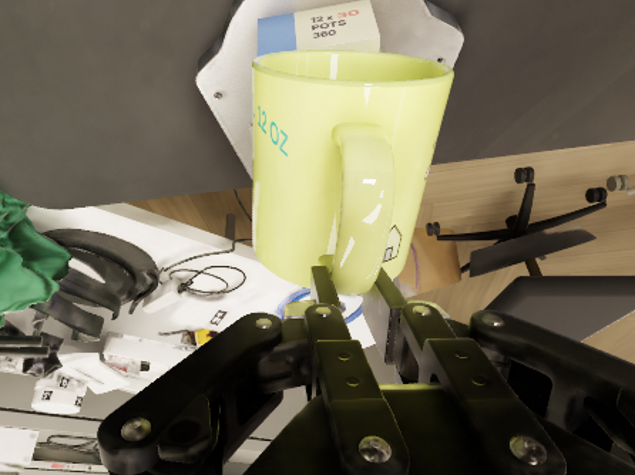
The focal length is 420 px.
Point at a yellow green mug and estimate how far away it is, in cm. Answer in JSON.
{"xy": [336, 196], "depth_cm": 17.1}
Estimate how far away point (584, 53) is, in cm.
31.3
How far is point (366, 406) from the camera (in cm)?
8.0
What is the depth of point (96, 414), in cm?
147.8
